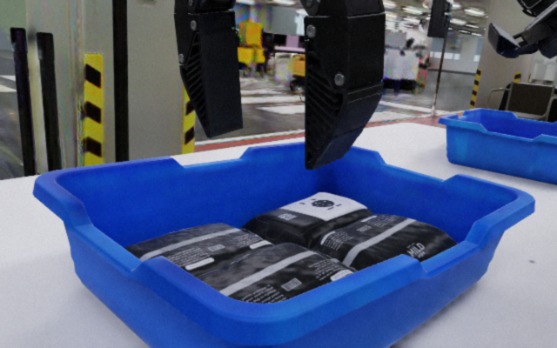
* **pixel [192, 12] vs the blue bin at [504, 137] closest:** pixel [192, 12]
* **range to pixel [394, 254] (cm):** 36
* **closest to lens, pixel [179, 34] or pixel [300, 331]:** pixel [300, 331]
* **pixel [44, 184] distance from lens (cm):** 30
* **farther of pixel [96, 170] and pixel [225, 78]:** pixel [96, 170]
